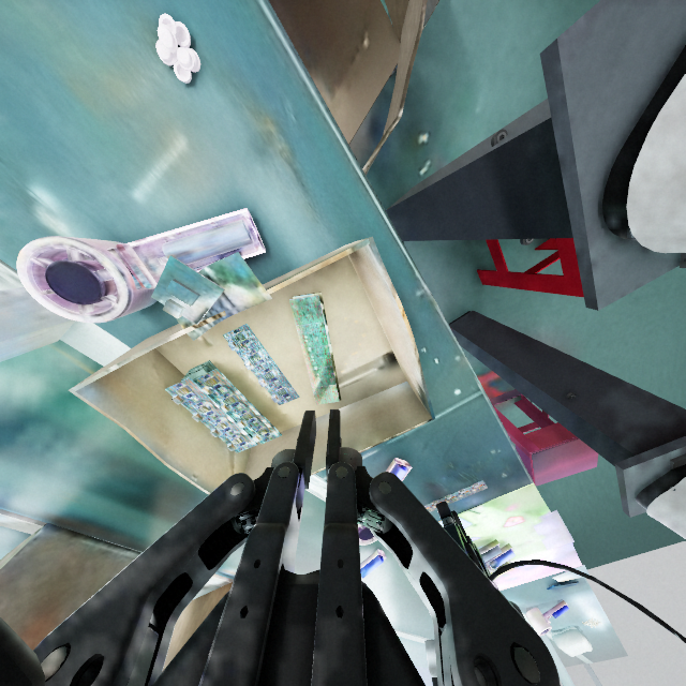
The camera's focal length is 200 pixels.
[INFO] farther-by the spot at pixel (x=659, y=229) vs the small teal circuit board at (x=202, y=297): 3.5 cm
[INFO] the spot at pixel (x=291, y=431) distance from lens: 28.5 cm
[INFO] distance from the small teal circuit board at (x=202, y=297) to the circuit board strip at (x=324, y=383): 16.7 cm
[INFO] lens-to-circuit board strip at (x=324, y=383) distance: 25.4 cm
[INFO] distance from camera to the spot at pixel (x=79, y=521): 37.3 cm
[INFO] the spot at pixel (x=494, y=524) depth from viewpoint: 46.6 cm
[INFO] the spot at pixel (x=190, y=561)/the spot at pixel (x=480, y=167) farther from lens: The spot at pixel (x=480, y=167)
